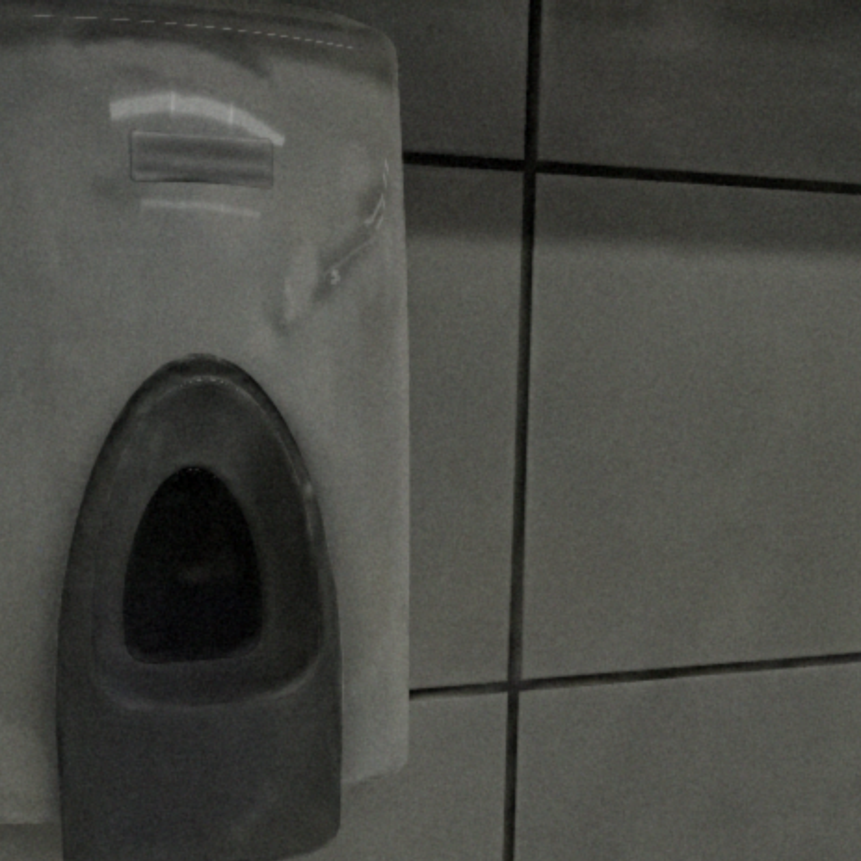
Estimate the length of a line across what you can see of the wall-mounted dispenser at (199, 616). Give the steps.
Physical size ≈ 7.4 cm
Endpoints: (57, 624), (338, 609)
Size in the image = √((338 − 57)² + (624 − 609)²) = 281 px
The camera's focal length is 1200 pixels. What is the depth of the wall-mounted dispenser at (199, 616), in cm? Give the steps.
Distance = focal length × physical size ÷ size in the image = 1200 × 7.4 ÷ 281 = 31.6 cm
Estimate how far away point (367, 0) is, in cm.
42.0
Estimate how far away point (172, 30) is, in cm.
32.0
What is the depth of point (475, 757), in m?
0.473
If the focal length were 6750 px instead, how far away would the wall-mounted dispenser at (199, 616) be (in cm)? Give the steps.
Distance = focal length × physical size ÷ size in the image = 6750 × 7.4 ÷ 281 = 177.8 cm
